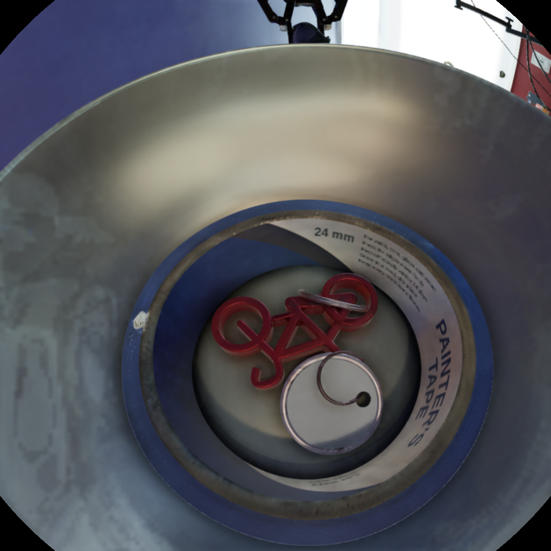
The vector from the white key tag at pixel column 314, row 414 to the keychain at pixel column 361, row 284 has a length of 4.7cm.
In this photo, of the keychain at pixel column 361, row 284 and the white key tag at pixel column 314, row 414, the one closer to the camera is the white key tag.
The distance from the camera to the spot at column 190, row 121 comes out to 8.5cm.
